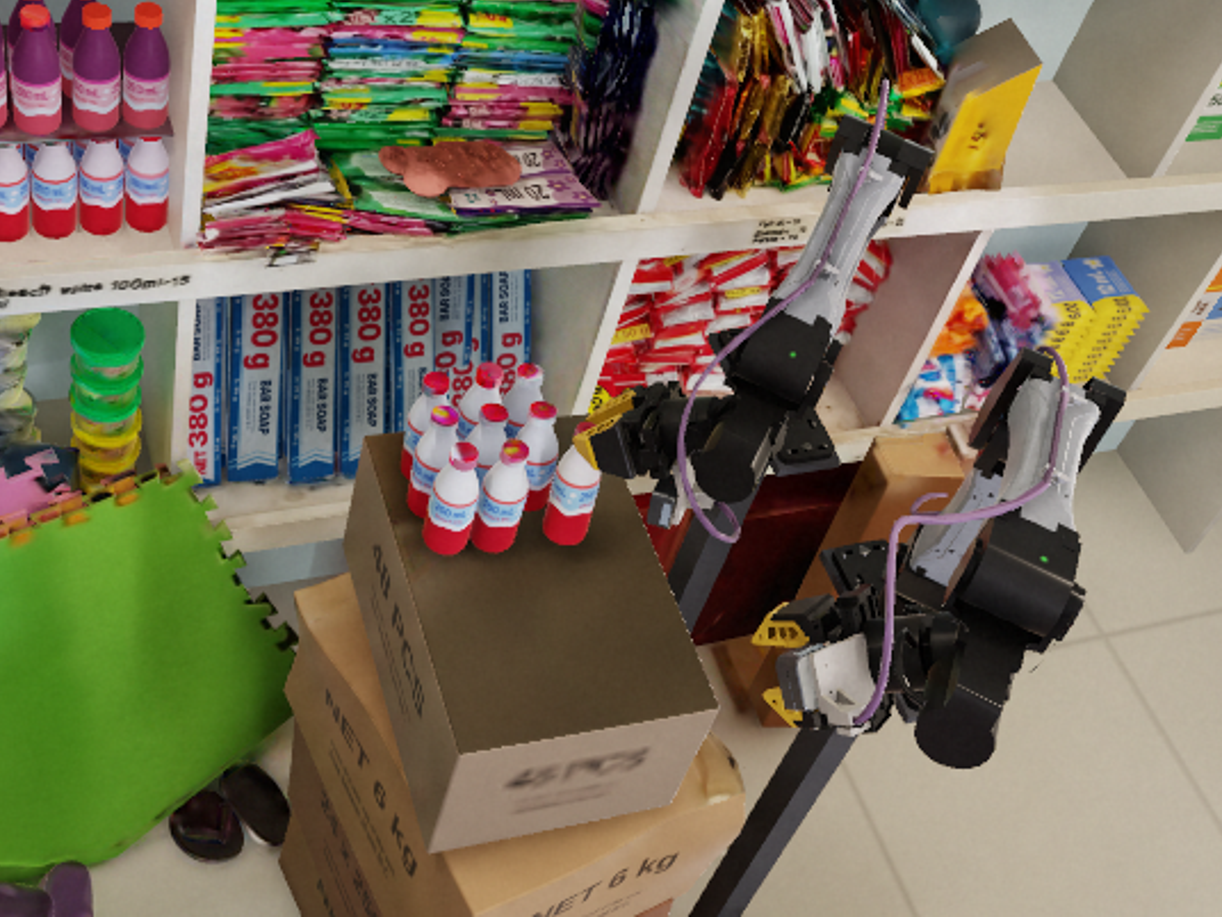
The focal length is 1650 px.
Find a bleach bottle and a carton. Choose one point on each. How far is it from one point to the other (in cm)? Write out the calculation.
Bleach bottle: at (575, 505), depth: about 163.7 cm
Carton: at (596, 664), depth: about 161.4 cm
Offset in the image plane: about 15.6 cm
Depth offset = 163.7 - 161.4 = 2.3 cm
Distance = sqrt(offset in the image plane^2 + depth offset^2) = sqrt(15.6^2 + 2.3^2) = 15.8 cm
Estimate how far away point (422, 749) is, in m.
1.624
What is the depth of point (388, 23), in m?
1.789
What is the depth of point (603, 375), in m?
2.326
